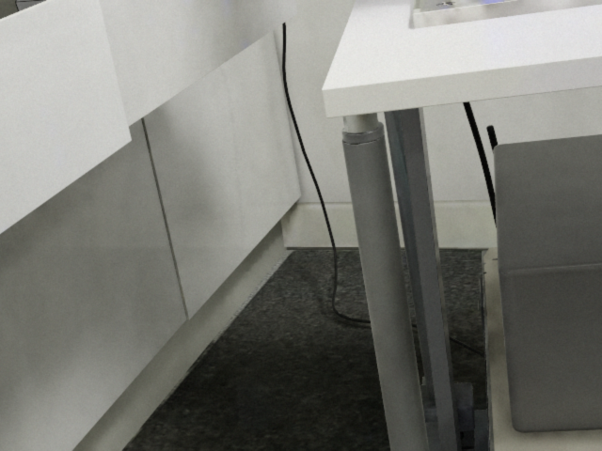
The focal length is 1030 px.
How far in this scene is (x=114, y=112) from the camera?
99.9cm

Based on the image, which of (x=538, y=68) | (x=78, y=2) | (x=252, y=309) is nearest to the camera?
(x=538, y=68)

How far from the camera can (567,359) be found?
3.331ft

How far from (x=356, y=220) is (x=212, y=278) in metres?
1.037

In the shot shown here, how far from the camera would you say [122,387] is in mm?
1660

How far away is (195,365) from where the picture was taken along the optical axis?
6.524ft

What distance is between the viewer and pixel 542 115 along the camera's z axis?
6.937 ft

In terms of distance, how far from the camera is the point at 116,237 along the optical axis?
1646mm

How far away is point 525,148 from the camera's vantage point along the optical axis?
1305mm

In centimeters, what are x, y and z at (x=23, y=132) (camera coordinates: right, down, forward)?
(-23.4, -7.8, 86.4)

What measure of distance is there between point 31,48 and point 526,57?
0.412 meters

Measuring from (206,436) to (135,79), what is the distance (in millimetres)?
827

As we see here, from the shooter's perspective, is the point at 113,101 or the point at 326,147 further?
the point at 326,147

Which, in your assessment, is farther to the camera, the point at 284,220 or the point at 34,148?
the point at 284,220

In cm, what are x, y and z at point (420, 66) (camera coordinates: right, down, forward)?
(9.7, -12.9, 83.4)

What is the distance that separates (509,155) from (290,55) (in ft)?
3.401

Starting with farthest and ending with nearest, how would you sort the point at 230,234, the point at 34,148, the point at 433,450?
1. the point at 230,234
2. the point at 433,450
3. the point at 34,148

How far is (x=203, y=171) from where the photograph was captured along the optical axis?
1926mm

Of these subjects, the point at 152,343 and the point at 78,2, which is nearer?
the point at 78,2

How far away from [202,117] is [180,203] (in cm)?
18.5

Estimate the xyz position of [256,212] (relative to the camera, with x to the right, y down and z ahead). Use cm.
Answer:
(-9.3, -2.6, 214.3)

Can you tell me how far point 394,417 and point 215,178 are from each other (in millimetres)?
1029

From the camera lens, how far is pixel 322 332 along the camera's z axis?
203.7 centimetres
